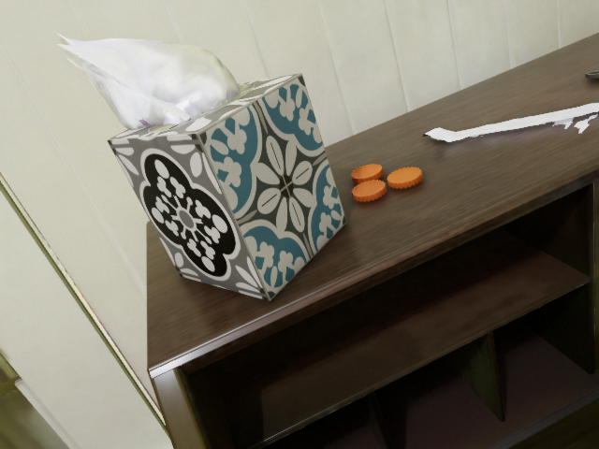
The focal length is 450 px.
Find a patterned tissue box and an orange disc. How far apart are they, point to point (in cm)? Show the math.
Patterned tissue box: at (221, 160), depth ≈ 27.8 cm
Orange disc: at (359, 194), depth ≈ 41.2 cm
Difference in the image plane ≈ 10.4 cm
Depth difference = 41.2 − 27.8 = 13.4 cm
Straight-line distance = √(difference in the image plane² + depth difference²) = √(10.4² + 13.4²) = 17.0 cm
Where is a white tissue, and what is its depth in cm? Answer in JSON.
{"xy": [496, 127], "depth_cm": 44.6}
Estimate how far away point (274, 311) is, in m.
0.314
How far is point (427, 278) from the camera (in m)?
0.480
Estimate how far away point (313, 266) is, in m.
0.346
